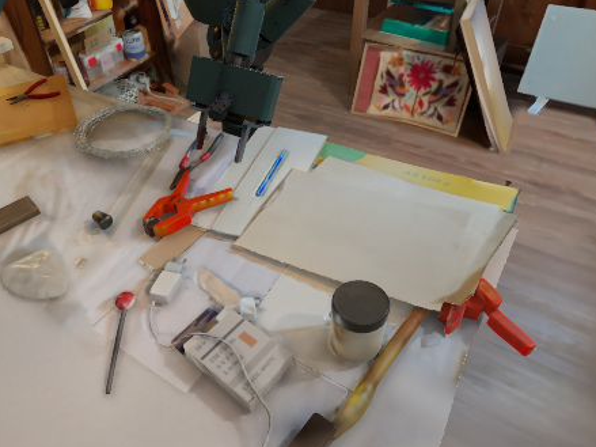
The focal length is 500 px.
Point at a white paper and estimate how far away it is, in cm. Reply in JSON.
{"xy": [239, 266], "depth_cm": 74.7}
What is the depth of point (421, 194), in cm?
81.5
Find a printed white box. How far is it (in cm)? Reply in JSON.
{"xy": [259, 362], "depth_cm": 59.7}
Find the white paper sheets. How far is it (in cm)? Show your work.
Location: (317, 219)
Opposite edges: (268, 205), (457, 263)
Apparent span = √((457 − 268)² + (263 − 205)²) = 198 px
True span ≈ 29.8 cm
Depth = focal length × true span / apparent span = 500 × 29.8 / 198 = 75.3 cm
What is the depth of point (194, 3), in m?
1.255
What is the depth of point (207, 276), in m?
0.729
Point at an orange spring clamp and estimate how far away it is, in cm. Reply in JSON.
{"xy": [163, 204], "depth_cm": 83.6}
